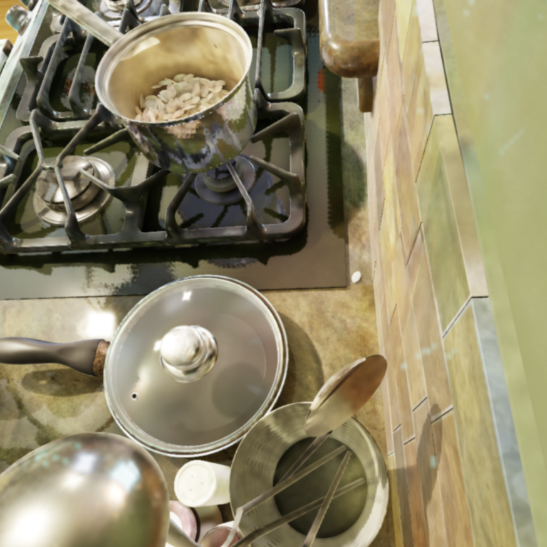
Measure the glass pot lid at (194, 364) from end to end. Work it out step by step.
True size ≈ 19.0 cm
Edge pixels: (128, 431), (259, 299)
Apparent size = √((259 - 128)² + (431 - 299)²) = 186 px
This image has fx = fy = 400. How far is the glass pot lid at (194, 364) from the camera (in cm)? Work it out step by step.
Depth = focal length × true size / apparent size = 400 × 19.0 / 186 = 40.9 cm
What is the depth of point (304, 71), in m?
0.599
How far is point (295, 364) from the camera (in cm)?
46.0
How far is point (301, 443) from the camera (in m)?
0.423
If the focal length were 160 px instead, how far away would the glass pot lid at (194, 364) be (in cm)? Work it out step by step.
Depth = focal length × true size / apparent size = 160 × 19.0 / 186 = 16.3 cm
